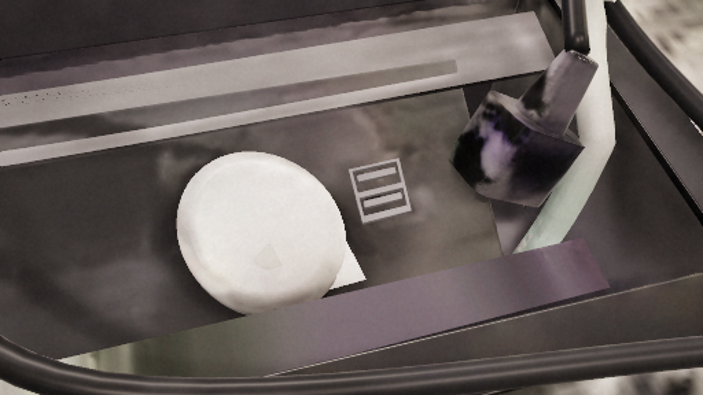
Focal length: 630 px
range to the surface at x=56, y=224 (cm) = 15.1
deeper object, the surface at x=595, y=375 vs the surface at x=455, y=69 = surface at x=455, y=69
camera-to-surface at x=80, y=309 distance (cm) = 14.9
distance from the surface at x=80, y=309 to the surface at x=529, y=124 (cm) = 11.7
